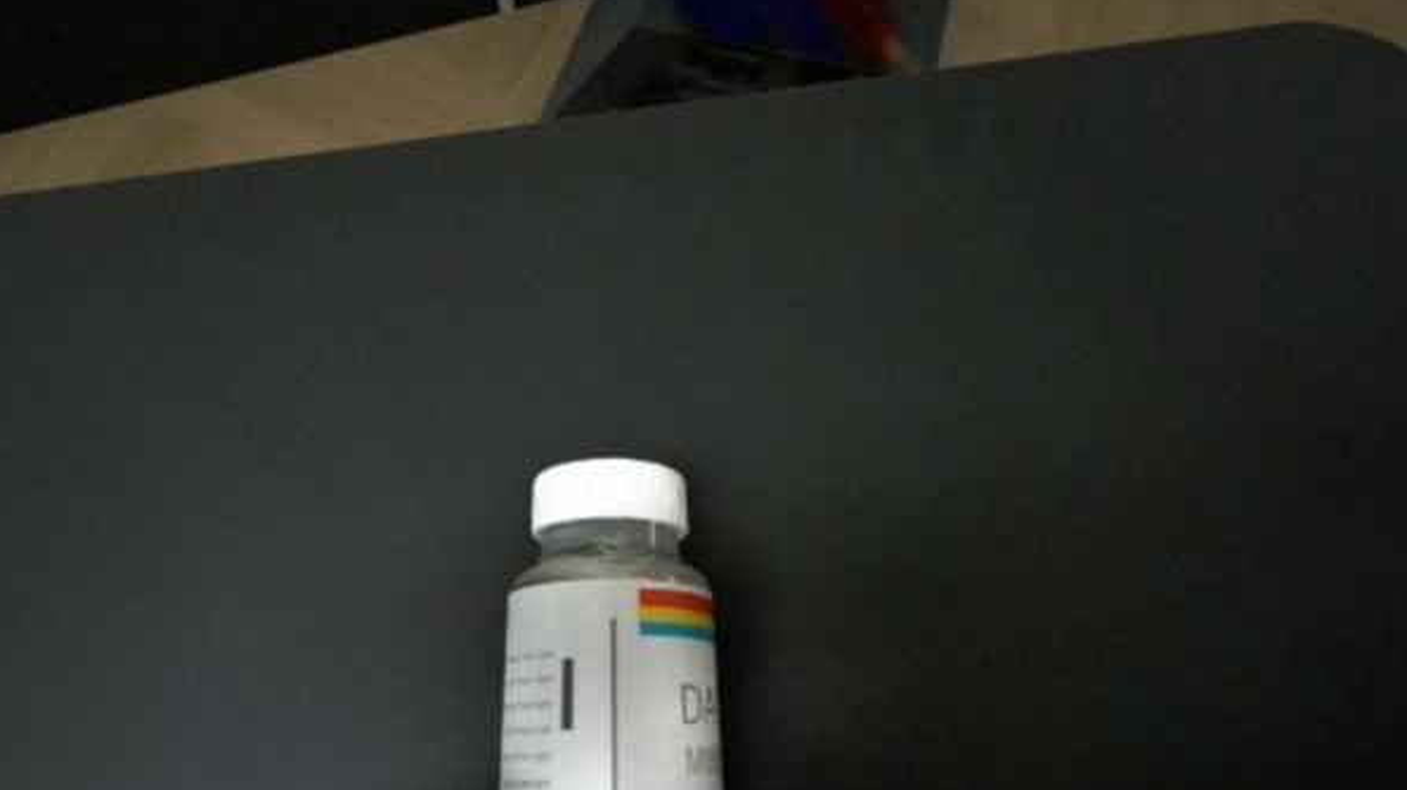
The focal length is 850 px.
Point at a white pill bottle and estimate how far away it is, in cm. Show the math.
Pixel: (616, 680)
Edges: (501, 762), (720, 762)
Size in the image = 720 - 501 = 219 px
Real size ~ 4.7 cm
Distance = focal length * real size / size in the image = 850 * 4.7 / 219 = 18.2 cm
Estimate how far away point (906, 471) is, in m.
0.252
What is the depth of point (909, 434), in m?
0.257
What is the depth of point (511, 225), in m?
0.292
